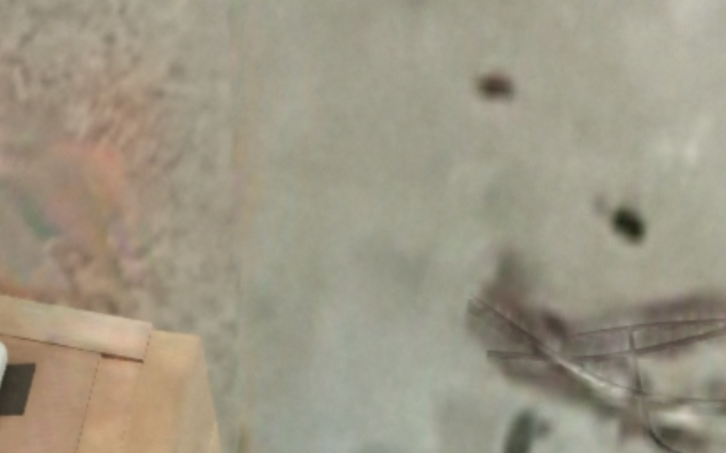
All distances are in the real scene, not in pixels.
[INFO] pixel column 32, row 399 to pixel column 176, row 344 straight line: 7 centimetres
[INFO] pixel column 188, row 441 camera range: 206 centimetres
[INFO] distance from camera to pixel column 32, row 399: 204 centimetres
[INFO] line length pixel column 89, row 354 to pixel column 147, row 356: 3 centimetres
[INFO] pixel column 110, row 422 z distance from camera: 203 centimetres
